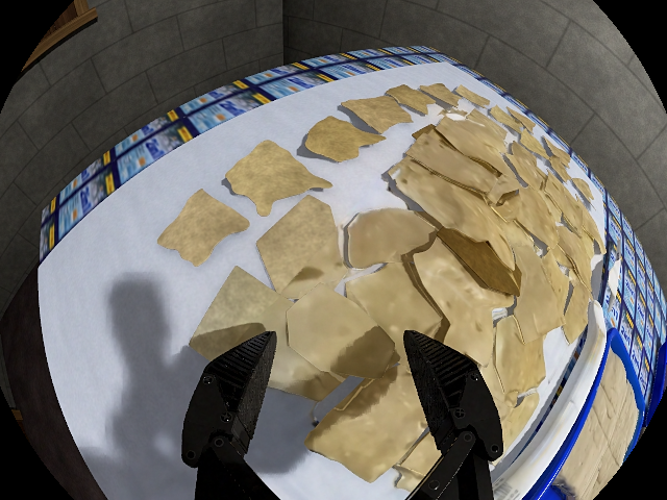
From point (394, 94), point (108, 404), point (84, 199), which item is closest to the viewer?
point (108, 404)

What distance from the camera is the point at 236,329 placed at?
170 millimetres

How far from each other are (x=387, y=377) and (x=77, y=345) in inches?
11.63

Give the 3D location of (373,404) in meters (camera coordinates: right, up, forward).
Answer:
(0.029, -0.110, 0.151)

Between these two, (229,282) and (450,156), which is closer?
(229,282)

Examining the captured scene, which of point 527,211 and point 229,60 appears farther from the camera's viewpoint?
point 229,60

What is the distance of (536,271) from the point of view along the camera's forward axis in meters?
0.209

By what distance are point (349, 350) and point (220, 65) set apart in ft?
5.737

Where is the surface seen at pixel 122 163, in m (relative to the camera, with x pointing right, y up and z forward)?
(-0.294, 0.121, 0.242)

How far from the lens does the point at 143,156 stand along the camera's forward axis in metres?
0.248

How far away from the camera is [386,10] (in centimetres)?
75.9

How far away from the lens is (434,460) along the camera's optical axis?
0.132m

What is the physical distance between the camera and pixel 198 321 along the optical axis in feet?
0.565

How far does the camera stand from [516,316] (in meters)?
0.188

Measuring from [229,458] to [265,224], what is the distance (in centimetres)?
18.4

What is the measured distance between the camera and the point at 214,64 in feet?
3.662

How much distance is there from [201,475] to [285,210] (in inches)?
8.14
